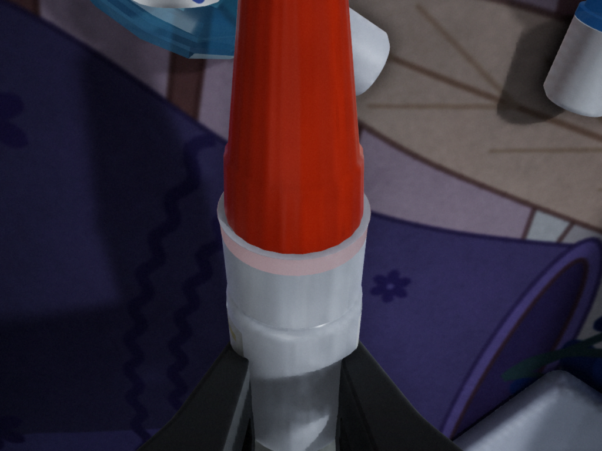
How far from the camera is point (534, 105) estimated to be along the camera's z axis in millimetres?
125

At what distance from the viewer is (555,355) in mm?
163

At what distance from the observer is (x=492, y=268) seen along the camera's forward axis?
5.80 inches

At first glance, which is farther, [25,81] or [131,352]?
[131,352]

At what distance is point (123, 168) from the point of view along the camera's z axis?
13.1 cm

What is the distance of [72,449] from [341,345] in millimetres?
123

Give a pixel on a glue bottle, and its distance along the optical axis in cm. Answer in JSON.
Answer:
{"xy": [299, 302], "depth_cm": 8.4}

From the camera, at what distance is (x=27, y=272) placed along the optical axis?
0.480 ft

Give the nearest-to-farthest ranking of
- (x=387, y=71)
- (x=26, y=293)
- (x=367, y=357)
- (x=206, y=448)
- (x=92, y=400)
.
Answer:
1. (x=206, y=448)
2. (x=367, y=357)
3. (x=387, y=71)
4. (x=26, y=293)
5. (x=92, y=400)

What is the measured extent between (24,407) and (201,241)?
0.250 ft

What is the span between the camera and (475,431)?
0.577ft

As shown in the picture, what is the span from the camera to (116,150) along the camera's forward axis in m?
0.129

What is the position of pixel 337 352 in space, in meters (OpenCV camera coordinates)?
(0.005, 0.019, 0.094)

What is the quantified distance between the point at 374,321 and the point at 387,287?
11 mm

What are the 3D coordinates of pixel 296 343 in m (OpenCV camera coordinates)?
(-0.001, 0.017, 0.089)

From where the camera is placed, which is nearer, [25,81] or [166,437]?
[166,437]

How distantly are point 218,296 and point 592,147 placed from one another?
0.089m

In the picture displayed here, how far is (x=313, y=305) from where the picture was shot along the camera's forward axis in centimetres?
8.5
